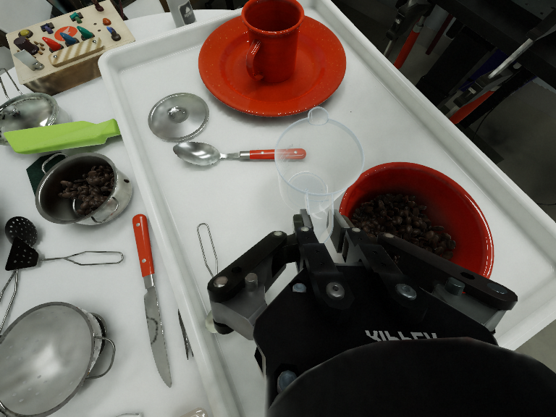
### Determine how far the end effector tips are from the slotted utensil at column 27, row 254. Measure in millimeters. Leave out the unit.
369

### Determine how far the end effector tips are from the lime green slab at column 77, row 138. Measure in millimeters. Leave out the unit.
360

### Determine how far the end effector tips are from the flat steel lid at column 191, row 119. Measure in millimeters. Leave out the unit.
271

### Determine how far the end effector tips are from the red mug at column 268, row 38. Measure in millimeters. Leave out the unit.
274

